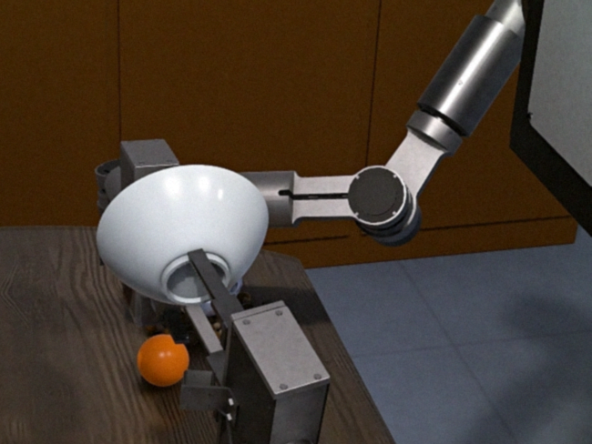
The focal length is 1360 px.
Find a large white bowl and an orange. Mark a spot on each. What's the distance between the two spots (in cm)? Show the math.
Large white bowl: pixel (157, 243), depth ~ 107.7 cm
Orange: pixel (157, 355), depth ~ 149.6 cm
Offset in the image plane ~ 12.0 cm
Depth offset = 149.6 - 107.7 = 41.9 cm
Straight-line distance = sqrt(offset in the image plane**2 + depth offset**2) = sqrt(12.0**2 + 41.9**2) = 43.6 cm
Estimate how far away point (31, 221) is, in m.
2.93
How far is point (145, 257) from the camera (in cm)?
108.5
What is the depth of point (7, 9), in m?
2.68
